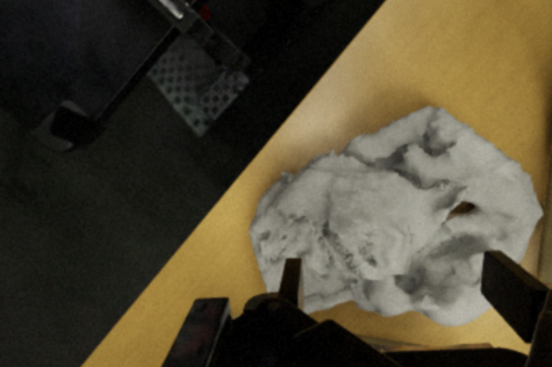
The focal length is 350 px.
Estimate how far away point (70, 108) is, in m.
0.283
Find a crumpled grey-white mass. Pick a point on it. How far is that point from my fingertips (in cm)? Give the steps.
Where the fingertips would meet: at (388, 263), depth ≈ 17.1 cm
Crumpled grey-white mass: at (346, 237), depth ≈ 24.2 cm
Ahead = object depth - fingertip depth = 24.2 - 17.1 = 7.1 cm
Right of the fingertips ≈ -1.7 cm
Down from the fingertips ≈ -0.6 cm
Straight-line distance = √(ahead² + right² + down²) = √(7.1² + (-1.7)² + (-0.6)²) = 7.3 cm
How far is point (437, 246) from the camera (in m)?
0.302
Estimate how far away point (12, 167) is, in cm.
103.6
